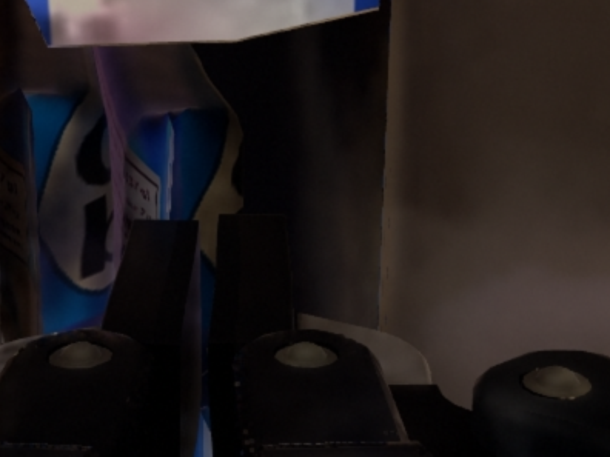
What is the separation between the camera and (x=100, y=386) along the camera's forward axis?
0.10m

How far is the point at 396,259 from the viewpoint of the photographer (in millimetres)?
144

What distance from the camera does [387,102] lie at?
0.14 meters

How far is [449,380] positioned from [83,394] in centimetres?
5.5

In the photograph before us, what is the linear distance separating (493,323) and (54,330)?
0.188 ft

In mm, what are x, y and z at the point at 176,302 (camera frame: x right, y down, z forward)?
(-12, 7, 125)

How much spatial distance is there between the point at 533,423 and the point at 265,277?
0.04 m

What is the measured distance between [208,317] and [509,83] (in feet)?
0.21

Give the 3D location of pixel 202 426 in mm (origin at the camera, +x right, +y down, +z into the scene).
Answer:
(-13, 25, 171)

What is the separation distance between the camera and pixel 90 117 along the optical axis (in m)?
0.17

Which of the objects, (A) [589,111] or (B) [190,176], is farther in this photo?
(B) [190,176]

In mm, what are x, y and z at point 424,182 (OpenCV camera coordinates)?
(12, -5, 140)

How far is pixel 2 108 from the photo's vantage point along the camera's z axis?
15.7 centimetres

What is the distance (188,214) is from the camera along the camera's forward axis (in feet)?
0.56

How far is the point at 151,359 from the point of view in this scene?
108mm

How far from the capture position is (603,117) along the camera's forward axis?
4.98 inches

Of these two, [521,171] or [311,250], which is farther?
[311,250]

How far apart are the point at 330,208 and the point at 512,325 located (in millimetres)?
39

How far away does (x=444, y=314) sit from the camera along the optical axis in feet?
0.47

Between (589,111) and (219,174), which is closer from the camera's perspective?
(589,111)
